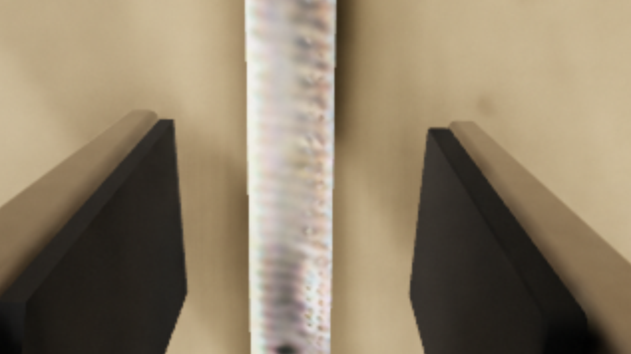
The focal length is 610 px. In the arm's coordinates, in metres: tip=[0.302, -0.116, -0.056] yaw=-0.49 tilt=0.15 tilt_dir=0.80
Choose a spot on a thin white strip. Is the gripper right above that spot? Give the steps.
Thin white strip: at (283, 66)
Where the gripper would land: (302, 207)
Gap right in the image ≈ -0.002 m
Gap up in the image ≈ 0.021 m
Image right, in the arm's axes = (cos(yaw), sin(yaw)) = (cos(-0.49), sin(-0.49)) = (0.882, -0.471)
Image up, in the arm's axes = (-sin(yaw), cos(yaw)) = (0.471, 0.882)
Move = gap right × image right + gap up × image up = -0.002 × (0.882, -0.471) + 0.021 × (0.471, 0.882) = (0.008, 0.019) m
Target = tip + move = (0.302, -0.116) + (0.008, 0.019) = (0.310, -0.097) m
Distance to move = √(0.008² + 0.019²) = 0.021 m
Lined up (within 0.02 m)? 0.021 ≥ 0.02, so no
